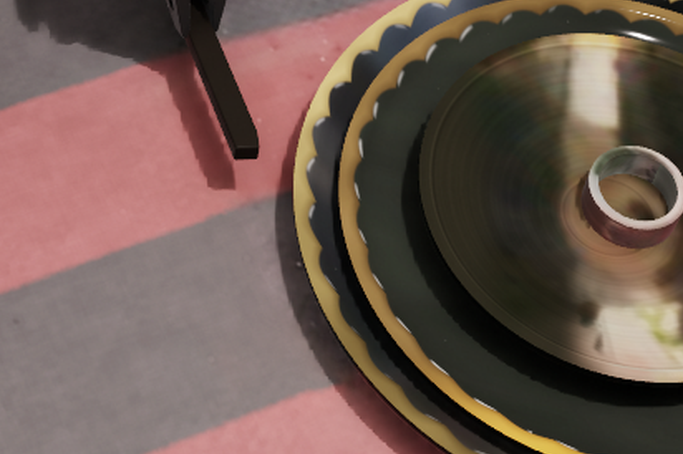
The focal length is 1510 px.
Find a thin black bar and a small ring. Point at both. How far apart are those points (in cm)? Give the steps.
Thin black bar: pixel (232, 123), depth ≈ 77.1 cm
Small ring: pixel (592, 199), depth ≈ 78.1 cm
Gap in the image plane ≈ 19.0 cm
Depth gap = 78.1 − 77.1 = 1.0 cm
Straight-line distance = √(gap in the image plane² + depth gap²) = √(19.0² + 1.0²) = 19.0 cm
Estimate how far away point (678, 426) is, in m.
0.726
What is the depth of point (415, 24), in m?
0.859
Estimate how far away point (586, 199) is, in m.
0.791
